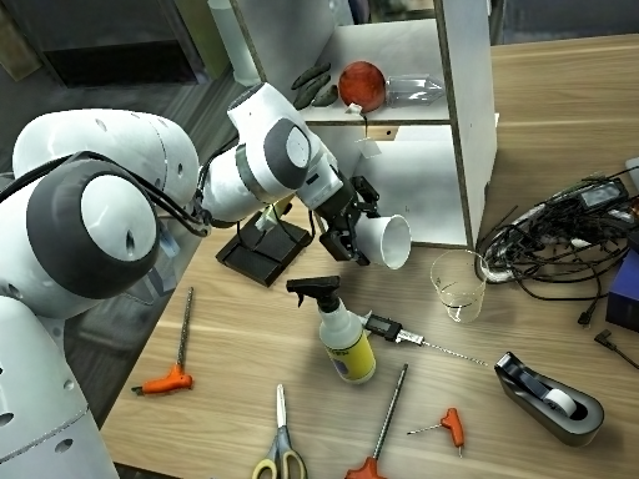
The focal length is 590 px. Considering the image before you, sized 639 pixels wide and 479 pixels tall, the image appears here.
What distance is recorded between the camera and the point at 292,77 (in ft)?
3.43

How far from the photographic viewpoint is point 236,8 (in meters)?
0.88

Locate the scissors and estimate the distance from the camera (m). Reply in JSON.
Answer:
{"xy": [282, 439], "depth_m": 0.967}

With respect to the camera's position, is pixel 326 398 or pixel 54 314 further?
pixel 326 398

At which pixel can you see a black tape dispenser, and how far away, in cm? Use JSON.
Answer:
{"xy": [565, 407], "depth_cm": 82.8}

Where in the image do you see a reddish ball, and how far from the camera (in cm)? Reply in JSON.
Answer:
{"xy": [367, 97], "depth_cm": 94.1}

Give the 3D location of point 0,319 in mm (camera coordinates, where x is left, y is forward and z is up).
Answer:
(215, 401, -54)

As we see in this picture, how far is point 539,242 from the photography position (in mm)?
1063

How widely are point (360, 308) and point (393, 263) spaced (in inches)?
5.49

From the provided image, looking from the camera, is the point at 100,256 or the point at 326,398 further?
the point at 326,398

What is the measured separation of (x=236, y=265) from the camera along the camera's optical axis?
4.074ft

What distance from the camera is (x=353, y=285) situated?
1154 mm

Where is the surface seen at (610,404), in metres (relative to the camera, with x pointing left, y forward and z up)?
(-0.429, 0.875, -0.244)

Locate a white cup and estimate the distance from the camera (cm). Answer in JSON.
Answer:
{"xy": [393, 246], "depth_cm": 104.3}

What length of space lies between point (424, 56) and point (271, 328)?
1.875 ft

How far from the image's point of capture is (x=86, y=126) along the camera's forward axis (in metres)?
0.52

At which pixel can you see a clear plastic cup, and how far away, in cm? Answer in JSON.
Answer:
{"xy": [462, 286], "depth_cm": 105.2}

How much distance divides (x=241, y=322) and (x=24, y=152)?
2.314ft

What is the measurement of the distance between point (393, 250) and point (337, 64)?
14.24 inches

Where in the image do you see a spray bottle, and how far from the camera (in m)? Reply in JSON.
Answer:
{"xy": [356, 354], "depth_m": 0.943}

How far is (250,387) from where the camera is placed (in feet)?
3.49

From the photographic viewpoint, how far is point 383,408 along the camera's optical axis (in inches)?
38.10

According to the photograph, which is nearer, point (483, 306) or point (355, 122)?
point (355, 122)
